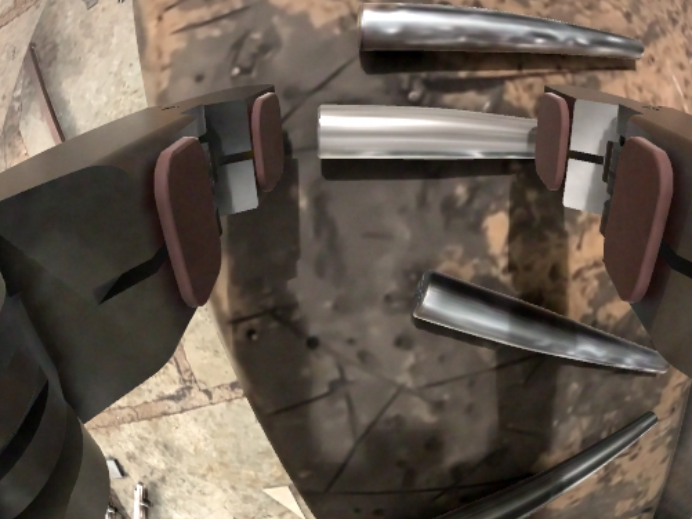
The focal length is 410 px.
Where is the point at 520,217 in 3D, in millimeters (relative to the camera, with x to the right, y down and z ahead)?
(78, -18, 171)

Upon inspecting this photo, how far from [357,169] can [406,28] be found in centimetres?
6.2

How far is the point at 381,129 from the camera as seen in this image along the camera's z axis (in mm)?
146

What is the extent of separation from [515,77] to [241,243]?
14.5 cm

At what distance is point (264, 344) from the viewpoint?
176 mm

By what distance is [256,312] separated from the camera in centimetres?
17.4

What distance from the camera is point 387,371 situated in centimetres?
17.7

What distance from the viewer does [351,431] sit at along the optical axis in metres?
0.180

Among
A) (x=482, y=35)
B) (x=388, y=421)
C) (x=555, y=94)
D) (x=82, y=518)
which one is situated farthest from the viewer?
(x=388, y=421)

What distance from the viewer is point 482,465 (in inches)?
7.24

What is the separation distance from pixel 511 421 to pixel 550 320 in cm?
5.9

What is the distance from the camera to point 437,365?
177 mm

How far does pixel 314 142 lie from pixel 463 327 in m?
0.098

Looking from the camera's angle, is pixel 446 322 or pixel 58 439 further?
pixel 446 322

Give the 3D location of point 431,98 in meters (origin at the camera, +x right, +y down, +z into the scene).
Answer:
(0.036, -0.070, 0.165)

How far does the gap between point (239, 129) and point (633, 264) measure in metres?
0.103

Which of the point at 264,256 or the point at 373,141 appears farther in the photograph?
the point at 264,256

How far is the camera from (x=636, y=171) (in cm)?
5.9

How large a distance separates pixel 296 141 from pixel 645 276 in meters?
0.142

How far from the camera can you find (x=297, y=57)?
163 millimetres

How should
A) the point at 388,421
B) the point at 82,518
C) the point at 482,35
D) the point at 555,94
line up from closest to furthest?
the point at 82,518
the point at 555,94
the point at 482,35
the point at 388,421

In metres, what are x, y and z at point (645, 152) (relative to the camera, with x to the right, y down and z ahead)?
(0.050, -0.017, 0.054)

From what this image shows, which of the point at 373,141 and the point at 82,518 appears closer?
the point at 82,518
